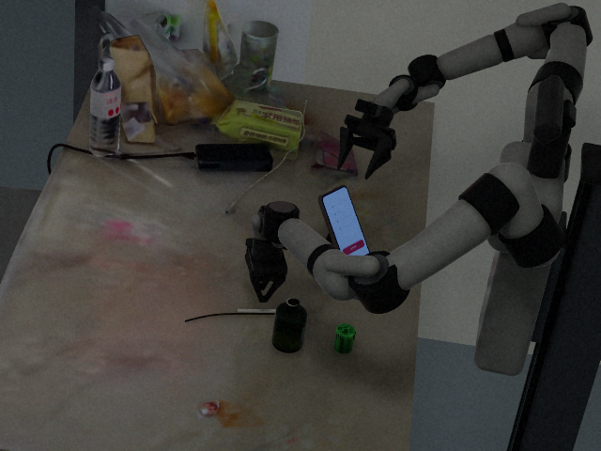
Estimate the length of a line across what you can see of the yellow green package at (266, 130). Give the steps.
Physical size ≈ 19.2 cm
Opposite edges: (217, 121), (300, 136)
Apparent size = √((300 − 217)² + (136 − 121)²) = 84 px
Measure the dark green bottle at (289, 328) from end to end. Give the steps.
Physical size ≈ 10.7 cm
Opposite edges: (286, 353), (293, 298)
Apparent size = √((293 − 286)² + (353 − 298)²) = 55 px
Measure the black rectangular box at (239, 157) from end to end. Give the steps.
Physical size ≈ 16.9 cm
Opposite edges: (196, 157), (272, 157)
Apparent size = 272 − 196 = 76 px
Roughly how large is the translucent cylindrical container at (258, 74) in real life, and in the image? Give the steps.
Physical size ≈ 17.0 cm
Opposite edges: (249, 91), (260, 20)
Apparent size = √((260 − 249)² + (91 − 20)²) = 72 px
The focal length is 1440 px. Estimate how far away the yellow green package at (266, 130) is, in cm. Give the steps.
Distance from the camera = focal length × physical size / apparent size = 1440 × 19.2 / 84 = 329.1 cm
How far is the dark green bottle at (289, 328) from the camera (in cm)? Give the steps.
Distance from the camera = focal length × physical size / apparent size = 1440 × 10.7 / 55 = 280.1 cm
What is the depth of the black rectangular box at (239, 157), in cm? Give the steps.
Distance from the camera = focal length × physical size / apparent size = 1440 × 16.9 / 76 = 320.2 cm
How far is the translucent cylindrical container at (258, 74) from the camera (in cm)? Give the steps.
Distance from the camera = focal length × physical size / apparent size = 1440 × 17.0 / 72 = 340.0 cm
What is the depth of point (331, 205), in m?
2.890
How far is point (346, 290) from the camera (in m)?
2.381
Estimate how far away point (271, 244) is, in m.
2.671
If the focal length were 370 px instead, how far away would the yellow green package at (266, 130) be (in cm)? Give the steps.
Distance from the camera = focal length × physical size / apparent size = 370 × 19.2 / 84 = 84.6 cm
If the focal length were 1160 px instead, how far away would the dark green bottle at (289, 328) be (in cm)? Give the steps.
Distance from the camera = focal length × physical size / apparent size = 1160 × 10.7 / 55 = 225.7 cm
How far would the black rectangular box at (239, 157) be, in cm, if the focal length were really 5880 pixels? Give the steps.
Distance from the camera = focal length × physical size / apparent size = 5880 × 16.9 / 76 = 1307.5 cm
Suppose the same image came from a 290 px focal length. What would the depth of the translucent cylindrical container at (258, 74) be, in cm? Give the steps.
Distance from the camera = focal length × physical size / apparent size = 290 × 17.0 / 72 = 68.5 cm
